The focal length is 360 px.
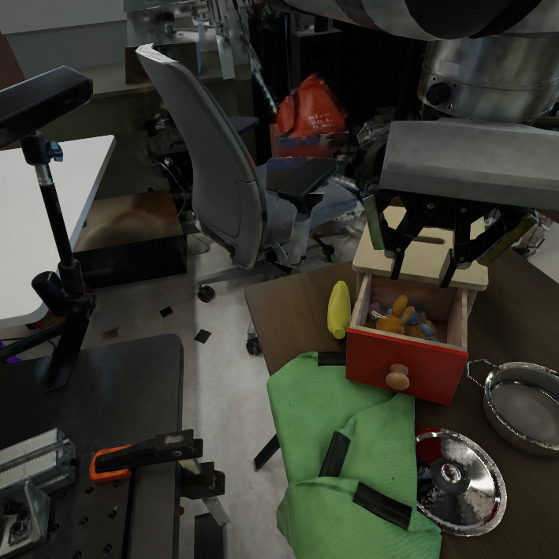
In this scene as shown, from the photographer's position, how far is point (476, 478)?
355 millimetres

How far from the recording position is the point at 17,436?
15.79 inches

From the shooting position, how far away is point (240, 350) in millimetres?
1374

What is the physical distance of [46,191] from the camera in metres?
0.424

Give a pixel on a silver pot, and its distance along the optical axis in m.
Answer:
[519,390], 0.423 m

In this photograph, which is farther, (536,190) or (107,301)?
(107,301)

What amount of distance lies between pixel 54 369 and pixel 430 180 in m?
0.484

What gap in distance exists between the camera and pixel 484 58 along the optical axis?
21.0 cm

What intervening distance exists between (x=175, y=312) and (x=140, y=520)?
4.150 feet

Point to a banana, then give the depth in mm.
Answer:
(343, 318), 492 mm

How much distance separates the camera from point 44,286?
1.637ft

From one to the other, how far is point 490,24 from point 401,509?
1.163ft

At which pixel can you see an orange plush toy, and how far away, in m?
(392,326), 0.416 m

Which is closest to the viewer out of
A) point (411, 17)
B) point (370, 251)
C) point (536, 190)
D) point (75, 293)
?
point (411, 17)

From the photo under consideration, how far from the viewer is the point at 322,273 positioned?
1.995 feet

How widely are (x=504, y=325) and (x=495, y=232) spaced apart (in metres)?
0.229

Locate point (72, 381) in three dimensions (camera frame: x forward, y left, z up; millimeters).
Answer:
(451, 258, -127)

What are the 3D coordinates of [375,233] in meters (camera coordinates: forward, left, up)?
(0.343, -0.090, 0.043)

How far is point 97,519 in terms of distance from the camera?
0.322 m

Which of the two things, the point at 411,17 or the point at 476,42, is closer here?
the point at 411,17
